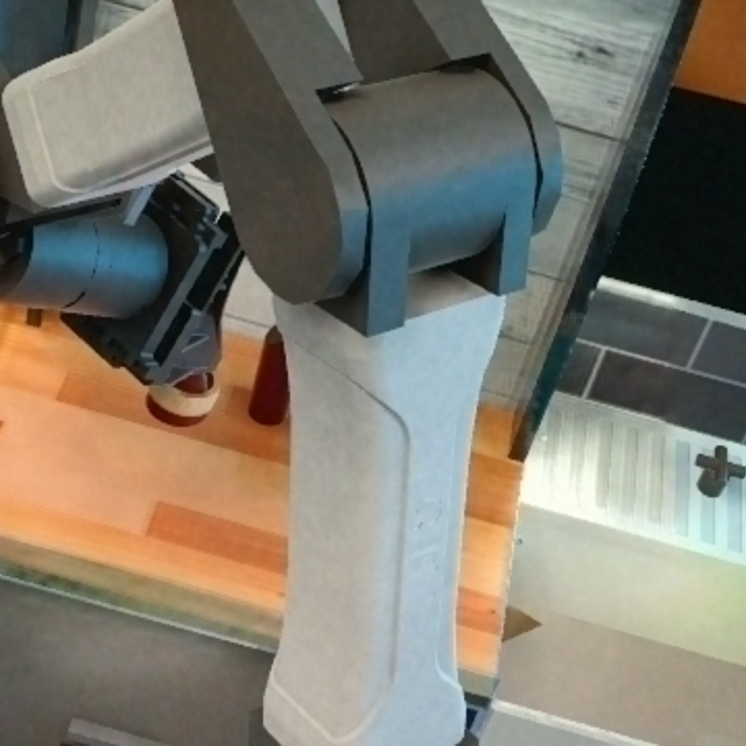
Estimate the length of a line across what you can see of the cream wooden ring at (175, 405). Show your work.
Physical size ≈ 3.6 cm
Edges: (159, 404), (219, 390)
Size in pixels = sqrt((219 - 159)^2 + (404 - 390)^2) = 62 px
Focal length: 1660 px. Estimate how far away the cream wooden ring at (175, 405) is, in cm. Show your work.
Depth = focal length * physical size / size in pixels = 1660 * 3.6 / 62 = 96.4 cm
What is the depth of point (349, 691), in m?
0.600
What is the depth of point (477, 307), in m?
0.544
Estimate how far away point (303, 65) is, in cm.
50.5
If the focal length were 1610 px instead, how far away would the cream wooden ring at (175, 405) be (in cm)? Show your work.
Depth = focal length * physical size / size in pixels = 1610 * 3.6 / 62 = 93.5 cm
